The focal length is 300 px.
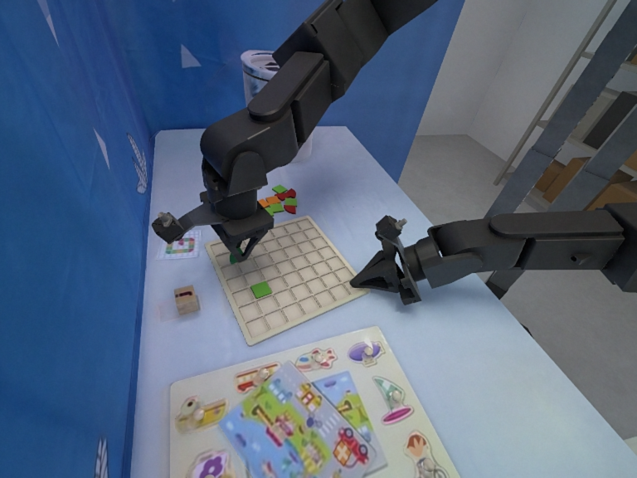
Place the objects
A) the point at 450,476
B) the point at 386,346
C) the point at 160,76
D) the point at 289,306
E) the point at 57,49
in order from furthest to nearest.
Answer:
the point at 160,76
the point at 289,306
the point at 386,346
the point at 450,476
the point at 57,49

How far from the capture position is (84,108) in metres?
0.324

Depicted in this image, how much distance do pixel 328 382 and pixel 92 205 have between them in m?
0.334

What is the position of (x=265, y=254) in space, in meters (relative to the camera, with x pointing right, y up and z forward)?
(-0.096, -0.028, 0.538)

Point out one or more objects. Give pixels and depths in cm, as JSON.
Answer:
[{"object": "wooden letter cube", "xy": [185, 299], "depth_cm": 42.1}, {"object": "beige wooden grid board", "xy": [305, 290], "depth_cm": 49.1}, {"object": "white shape sorter", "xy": [248, 66], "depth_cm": 65.1}]

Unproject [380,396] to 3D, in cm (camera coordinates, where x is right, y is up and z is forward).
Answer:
(8.0, -20.3, 38.2)

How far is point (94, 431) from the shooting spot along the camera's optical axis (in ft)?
0.789

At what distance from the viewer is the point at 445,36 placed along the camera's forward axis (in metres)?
0.936

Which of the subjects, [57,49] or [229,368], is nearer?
[57,49]

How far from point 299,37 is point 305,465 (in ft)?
1.711

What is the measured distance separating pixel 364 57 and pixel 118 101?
1.408ft

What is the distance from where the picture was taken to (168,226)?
1.143ft

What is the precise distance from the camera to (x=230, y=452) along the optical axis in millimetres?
319

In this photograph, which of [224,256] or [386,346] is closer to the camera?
[386,346]

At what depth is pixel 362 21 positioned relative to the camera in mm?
461

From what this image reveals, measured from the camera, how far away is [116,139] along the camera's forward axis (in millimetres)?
480

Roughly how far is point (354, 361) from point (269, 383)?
0.119 metres

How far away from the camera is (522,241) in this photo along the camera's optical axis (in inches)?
15.75
